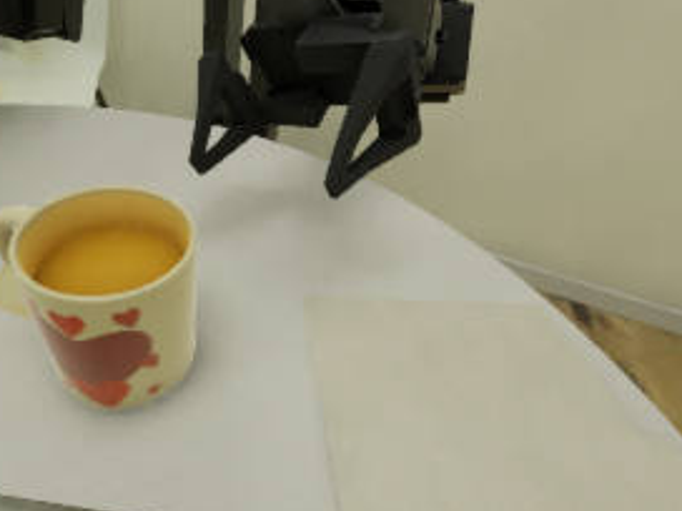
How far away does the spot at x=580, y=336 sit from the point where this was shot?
Roughly 36 cm.
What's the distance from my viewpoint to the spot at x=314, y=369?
The camera is 27 cm from the spot at x=314, y=369.
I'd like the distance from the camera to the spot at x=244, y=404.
Estimated at 24 cm.
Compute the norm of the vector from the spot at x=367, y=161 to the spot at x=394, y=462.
About 17 cm, straight-line.
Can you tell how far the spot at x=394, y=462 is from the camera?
The spot at x=394, y=462 sits about 24 cm away.
